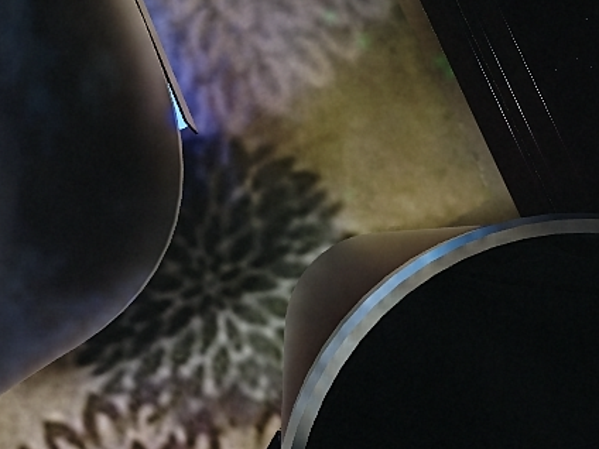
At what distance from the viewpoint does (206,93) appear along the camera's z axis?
1.272 ft

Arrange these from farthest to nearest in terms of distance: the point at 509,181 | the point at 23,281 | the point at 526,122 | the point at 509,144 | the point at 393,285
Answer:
the point at 509,181
the point at 509,144
the point at 526,122
the point at 23,281
the point at 393,285

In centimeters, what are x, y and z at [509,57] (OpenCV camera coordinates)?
(21.9, -17.4, 32.4)

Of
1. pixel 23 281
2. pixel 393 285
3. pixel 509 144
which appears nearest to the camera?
pixel 393 285

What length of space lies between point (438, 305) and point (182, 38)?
1.470ft

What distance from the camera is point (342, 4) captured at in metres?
0.396

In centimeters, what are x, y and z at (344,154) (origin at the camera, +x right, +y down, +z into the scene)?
(5.7, -8.8, 39.0)

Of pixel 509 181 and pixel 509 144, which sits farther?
pixel 509 181

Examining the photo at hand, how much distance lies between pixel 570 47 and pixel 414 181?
191mm

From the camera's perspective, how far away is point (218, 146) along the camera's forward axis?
1.267 feet

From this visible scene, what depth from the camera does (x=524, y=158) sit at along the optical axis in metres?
0.348

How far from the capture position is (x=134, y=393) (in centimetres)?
37.4

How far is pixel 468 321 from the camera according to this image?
33.7 centimetres

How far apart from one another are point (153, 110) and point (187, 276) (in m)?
0.214

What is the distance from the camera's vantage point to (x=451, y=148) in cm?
39.3

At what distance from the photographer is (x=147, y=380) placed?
0.374m

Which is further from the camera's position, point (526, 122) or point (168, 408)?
point (168, 408)

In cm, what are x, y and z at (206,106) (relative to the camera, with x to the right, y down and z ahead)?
(-11.8, -15.0, 38.7)

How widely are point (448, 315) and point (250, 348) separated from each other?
0.235 metres

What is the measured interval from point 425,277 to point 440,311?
0.263 meters

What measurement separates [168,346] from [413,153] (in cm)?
39.4

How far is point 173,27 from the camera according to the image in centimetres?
39.0

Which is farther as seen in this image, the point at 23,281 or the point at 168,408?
the point at 168,408
